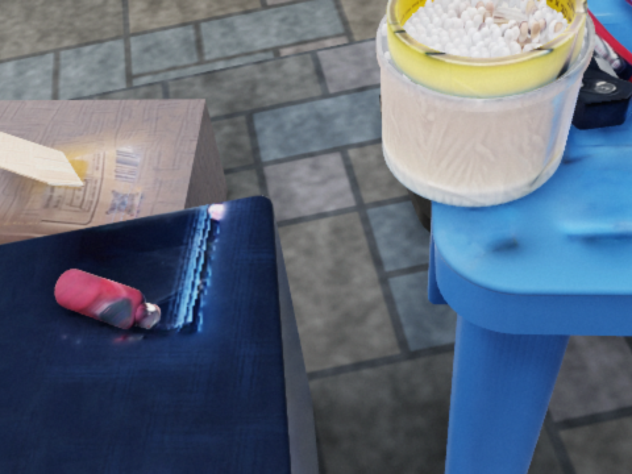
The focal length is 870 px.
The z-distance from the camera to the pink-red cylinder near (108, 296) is 24.0 in.
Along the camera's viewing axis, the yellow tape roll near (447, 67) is 14.5 in out.
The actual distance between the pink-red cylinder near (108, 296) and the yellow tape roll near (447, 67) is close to 13.2 in.
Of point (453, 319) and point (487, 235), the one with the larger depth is point (453, 319).
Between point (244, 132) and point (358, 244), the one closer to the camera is point (358, 244).
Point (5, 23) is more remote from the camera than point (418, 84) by 44.6 in.
